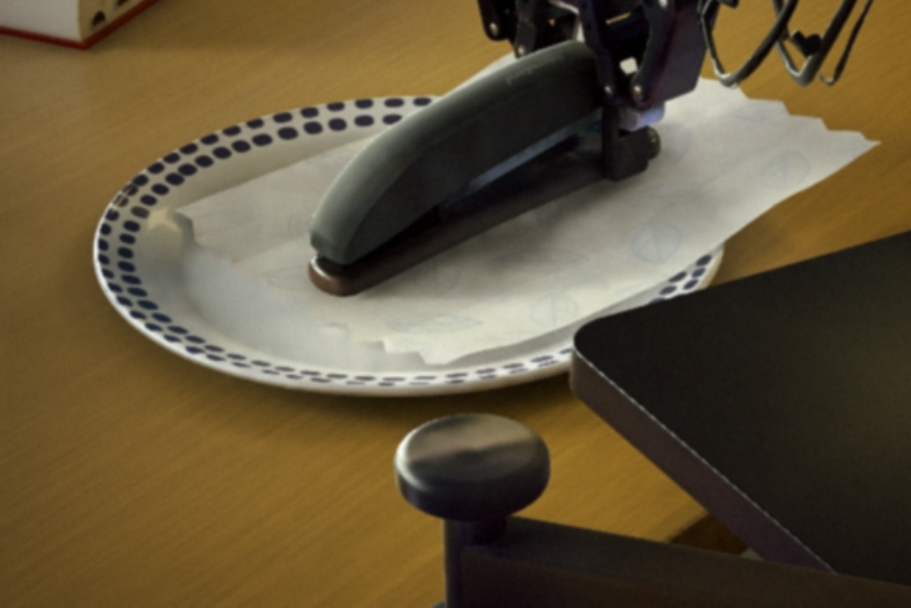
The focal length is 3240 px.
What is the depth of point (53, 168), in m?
1.45
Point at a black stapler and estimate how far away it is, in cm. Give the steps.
Position in the image: (457, 157)
Edges: (424, 107), (482, 233)
Apparent size = √((482 - 424)² + (233 - 107)²) = 139 px
Real size ≈ 6.0 cm
Depth = focal length × real size / apparent size = 3240 × 6.0 / 139 = 139.9 cm
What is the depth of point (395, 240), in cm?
134.8
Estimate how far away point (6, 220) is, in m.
1.41
